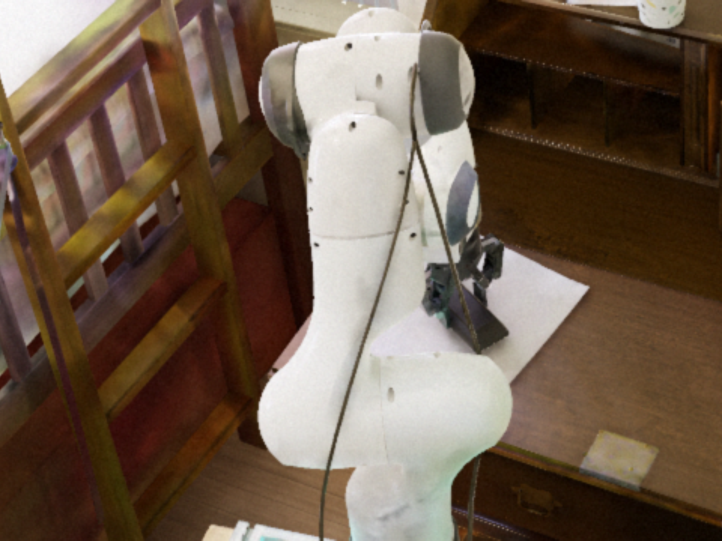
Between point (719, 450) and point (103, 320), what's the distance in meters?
1.16 metres
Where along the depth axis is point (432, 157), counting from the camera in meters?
2.21 metres
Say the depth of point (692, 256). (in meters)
2.52 metres
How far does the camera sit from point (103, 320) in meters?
3.03 metres
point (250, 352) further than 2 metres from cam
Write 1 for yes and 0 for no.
1
